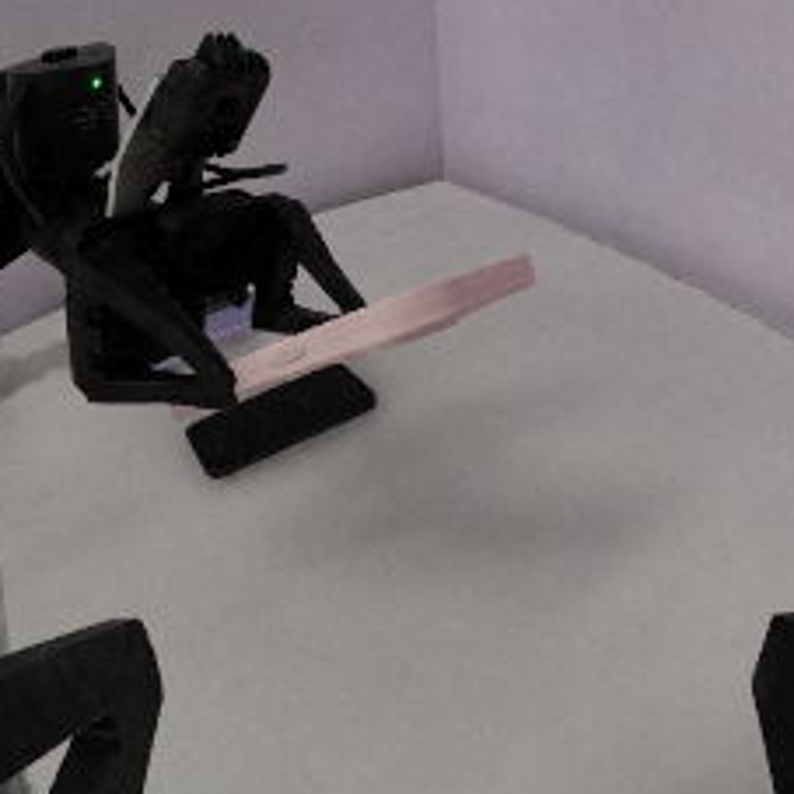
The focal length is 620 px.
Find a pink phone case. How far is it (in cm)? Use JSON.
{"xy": [505, 278], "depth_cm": 18.4}
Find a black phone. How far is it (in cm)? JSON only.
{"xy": [281, 417], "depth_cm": 46.8}
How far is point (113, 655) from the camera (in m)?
0.07
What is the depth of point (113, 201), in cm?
22.1
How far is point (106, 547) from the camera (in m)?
0.39
